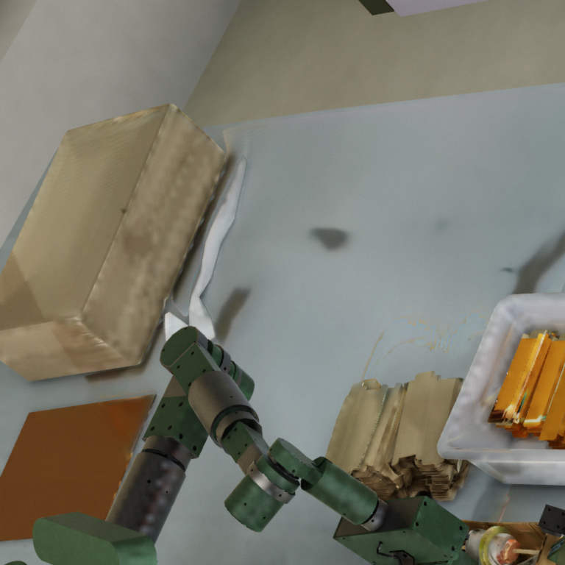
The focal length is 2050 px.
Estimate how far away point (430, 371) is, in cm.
260.9
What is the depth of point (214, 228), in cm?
328.1
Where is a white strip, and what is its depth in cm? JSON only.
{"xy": [196, 305], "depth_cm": 318.1}
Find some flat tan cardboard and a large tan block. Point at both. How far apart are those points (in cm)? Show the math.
Flat tan cardboard: at (418, 438), depth ≈ 254.9 cm
Large tan block: at (102, 237), depth ≈ 320.5 cm
Difference across the image ≈ 54.8 cm
Depth difference = 320.5 − 254.9 = 65.6 cm
Straight-line distance = √(difference across the image² + depth difference²) = √(54.8² + 65.6²) = 85.5 cm
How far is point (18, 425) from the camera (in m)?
3.314
